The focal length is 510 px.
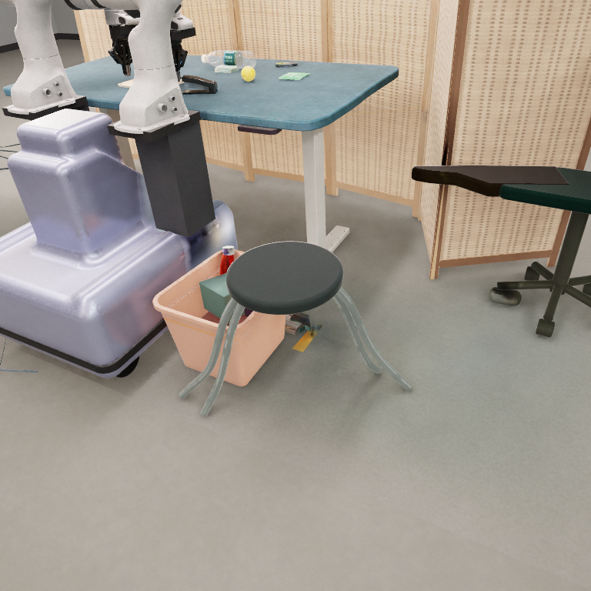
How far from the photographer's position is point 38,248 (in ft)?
5.413

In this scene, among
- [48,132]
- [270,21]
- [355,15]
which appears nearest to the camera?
[48,132]

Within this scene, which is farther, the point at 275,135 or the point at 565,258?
the point at 275,135

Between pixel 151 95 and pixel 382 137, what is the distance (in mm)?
1243

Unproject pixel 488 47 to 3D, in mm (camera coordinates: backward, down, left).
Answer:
(-1554, -750, -583)

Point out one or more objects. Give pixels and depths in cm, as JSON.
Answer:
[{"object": "stool", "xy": [272, 275], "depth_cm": 128.4}, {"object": "black stapler", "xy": [200, 85], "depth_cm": 175.1}, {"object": "clear water bottle", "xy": [245, 59], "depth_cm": 199.3}, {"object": "office chair", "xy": [505, 182], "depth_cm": 162.2}]

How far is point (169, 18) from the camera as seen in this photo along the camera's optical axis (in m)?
1.340

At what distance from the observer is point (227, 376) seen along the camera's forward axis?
1600 millimetres

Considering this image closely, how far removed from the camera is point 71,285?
1.486m

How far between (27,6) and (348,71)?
3.477 ft

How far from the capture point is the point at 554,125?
1.685 m

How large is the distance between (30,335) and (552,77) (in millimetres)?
1812

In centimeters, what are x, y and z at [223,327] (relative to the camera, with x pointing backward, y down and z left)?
(-137.3, 8.5, 19.2)

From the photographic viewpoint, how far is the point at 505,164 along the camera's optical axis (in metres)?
1.755

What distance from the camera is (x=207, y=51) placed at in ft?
8.599

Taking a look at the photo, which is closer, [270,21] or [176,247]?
[176,247]

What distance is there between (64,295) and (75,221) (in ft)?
0.742

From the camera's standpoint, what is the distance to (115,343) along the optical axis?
1.491 meters
